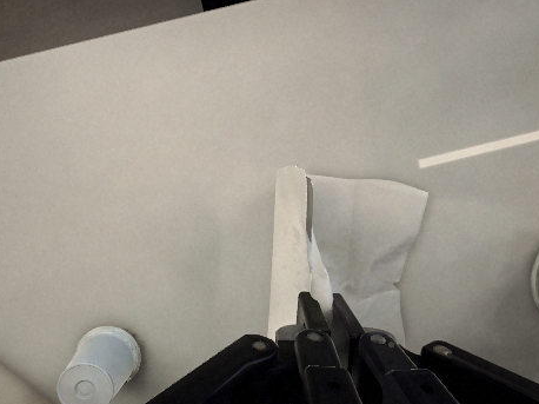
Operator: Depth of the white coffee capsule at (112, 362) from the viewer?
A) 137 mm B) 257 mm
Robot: B
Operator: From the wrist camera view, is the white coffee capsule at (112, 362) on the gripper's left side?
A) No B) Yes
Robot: B
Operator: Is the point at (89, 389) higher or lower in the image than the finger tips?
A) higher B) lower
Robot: B
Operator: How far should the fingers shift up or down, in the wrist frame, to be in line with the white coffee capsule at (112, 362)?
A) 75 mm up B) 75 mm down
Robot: B
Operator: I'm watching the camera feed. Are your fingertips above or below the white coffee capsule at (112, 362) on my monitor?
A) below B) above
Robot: B
